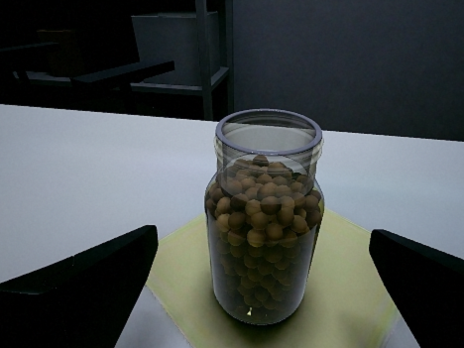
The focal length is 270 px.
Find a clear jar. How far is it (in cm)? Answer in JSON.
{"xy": [265, 218], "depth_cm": 8.5}
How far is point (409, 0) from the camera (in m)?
1.093
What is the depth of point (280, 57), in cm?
131.7
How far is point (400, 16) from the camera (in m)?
1.129
